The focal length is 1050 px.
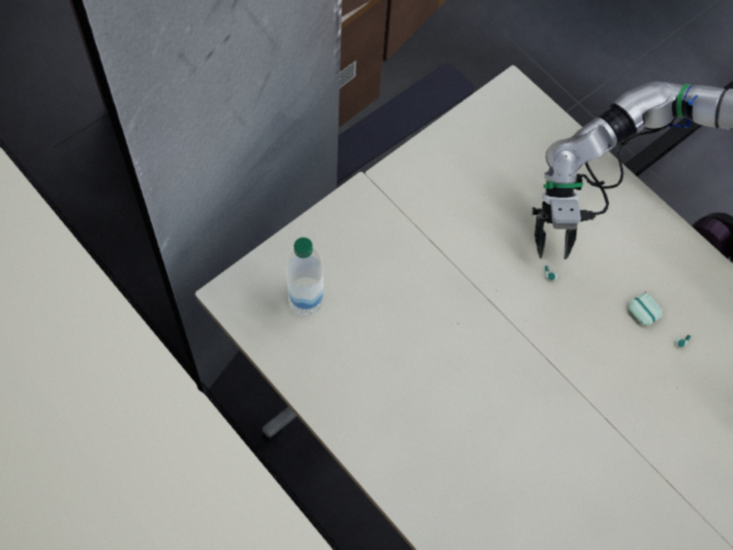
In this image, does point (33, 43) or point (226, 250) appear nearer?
point (226, 250)

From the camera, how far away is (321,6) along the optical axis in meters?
1.899

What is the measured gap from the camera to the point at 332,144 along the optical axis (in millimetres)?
2393

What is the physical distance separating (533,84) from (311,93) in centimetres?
44.4

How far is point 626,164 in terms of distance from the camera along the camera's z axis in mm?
2769

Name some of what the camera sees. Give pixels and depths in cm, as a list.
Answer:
- clear water bottle [301,285]: 173.9 cm
- mint green earbud case [644,312]: 186.6 cm

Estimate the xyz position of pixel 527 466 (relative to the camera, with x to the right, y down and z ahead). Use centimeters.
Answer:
(27.0, 32.2, 175.8)

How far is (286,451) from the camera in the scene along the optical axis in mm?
2538

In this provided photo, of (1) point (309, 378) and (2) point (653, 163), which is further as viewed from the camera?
(2) point (653, 163)

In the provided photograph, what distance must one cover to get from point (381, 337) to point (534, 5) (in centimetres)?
166.9

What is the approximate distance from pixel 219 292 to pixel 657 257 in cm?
80.7

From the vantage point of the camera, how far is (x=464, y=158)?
2015mm

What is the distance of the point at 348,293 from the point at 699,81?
165.5 centimetres

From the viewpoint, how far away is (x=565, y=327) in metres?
1.872

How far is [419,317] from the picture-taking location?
6.131 ft

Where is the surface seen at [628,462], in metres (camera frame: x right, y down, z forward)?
(0.443, 0.317, 1.768)

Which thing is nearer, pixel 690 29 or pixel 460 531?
pixel 460 531

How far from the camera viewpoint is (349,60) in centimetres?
269.6
